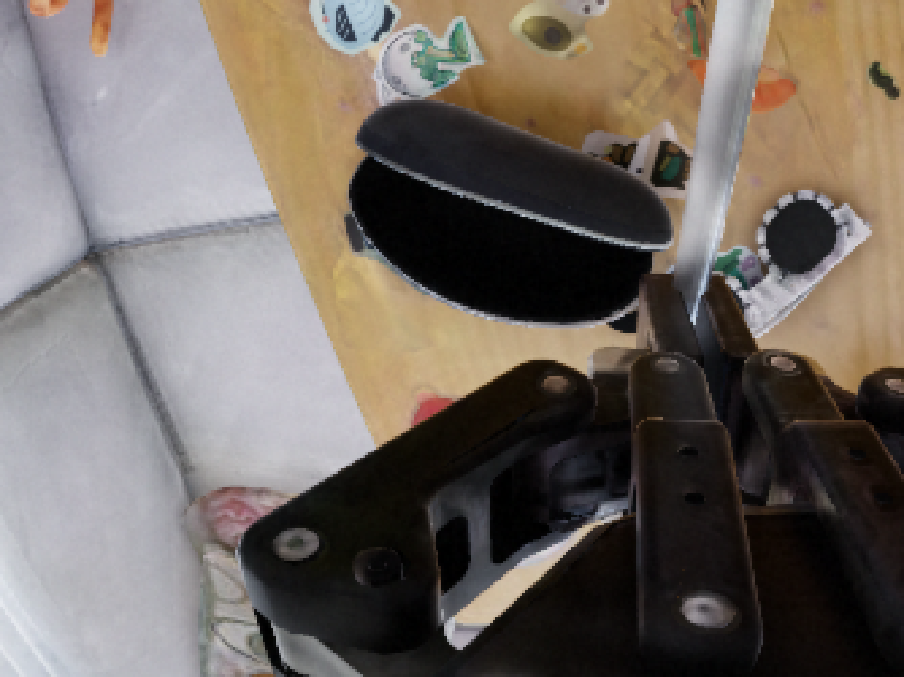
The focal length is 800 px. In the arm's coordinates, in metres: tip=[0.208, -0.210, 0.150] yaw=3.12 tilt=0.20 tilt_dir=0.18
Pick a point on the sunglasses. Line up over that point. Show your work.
Sunglasses: pixel (799, 226)
Where the gripper would land: (702, 94)
Error right in the picture ≈ 0.055 m
Error up in the picture ≈ -0.057 m
Picture right, in the arm's axes = (cos(yaw), sin(yaw)) = (cos(3.12), sin(3.12)) = (-1.000, 0.022)
Picture up, in the arm's axes = (-sin(yaw), cos(yaw)) = (-0.022, -1.000)
Move = error right · picture right + error up · picture up = 0.055 · (-1.000, 0.022) + (-0.057) · (-0.022, -1.000) = (-0.054, 0.058) m
New position = tip + move = (0.208, -0.210) + (-0.054, 0.058) = (0.154, -0.152) m
Length of the move = √((-0.054)² + 0.058²) = 0.079 m
Lined up already (within 0.02 m)? 0.079 ≥ 0.02, so no
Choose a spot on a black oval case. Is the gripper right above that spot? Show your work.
Black oval case: pixel (558, 212)
Where the gripper would land: (702, 94)
Error right in the picture ≈ -0.055 m
Error up in the picture ≈ -0.041 m
Picture right, in the arm's axes = (cos(yaw), sin(yaw)) = (cos(3.12), sin(3.12)) = (-1.000, 0.022)
Picture up, in the arm's axes = (-sin(yaw), cos(yaw)) = (-0.022, -1.000)
Move = error right · picture right + error up · picture up = -0.055 · (-1.000, 0.022) + (-0.041) · (-0.022, -1.000) = (0.056, 0.040) m
New position = tip + move = (0.208, -0.210) + (0.056, 0.040) = (0.264, -0.170) m
Length of the move = √(0.056² + 0.040²) = 0.069 m
Lined up (within 0.02 m)? 0.069 ≥ 0.02, so no
